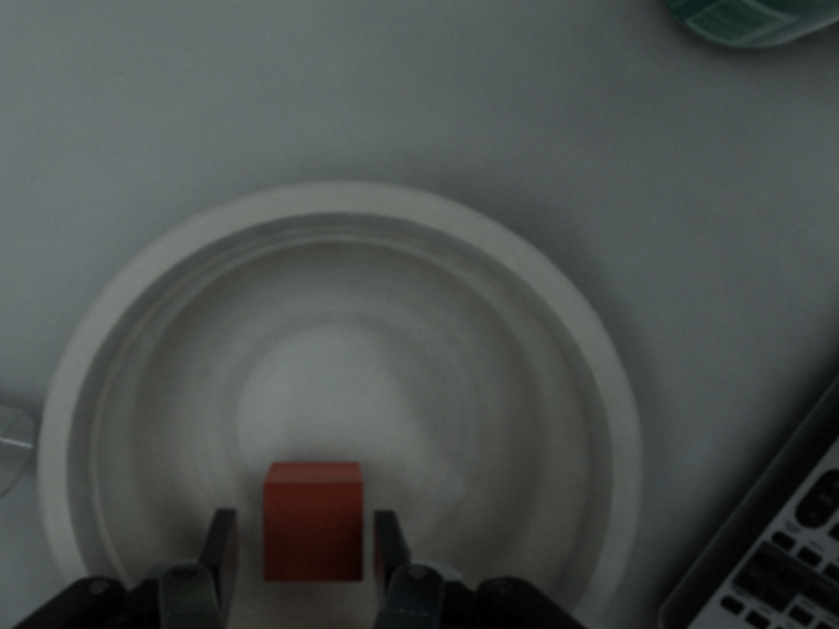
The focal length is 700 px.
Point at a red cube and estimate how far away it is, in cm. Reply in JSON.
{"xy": [301, 497], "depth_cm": 20.6}
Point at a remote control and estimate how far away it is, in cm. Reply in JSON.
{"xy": [822, 564], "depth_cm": 22.3}
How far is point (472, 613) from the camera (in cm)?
15.6
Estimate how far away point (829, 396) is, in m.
0.225
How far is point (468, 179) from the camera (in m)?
0.225
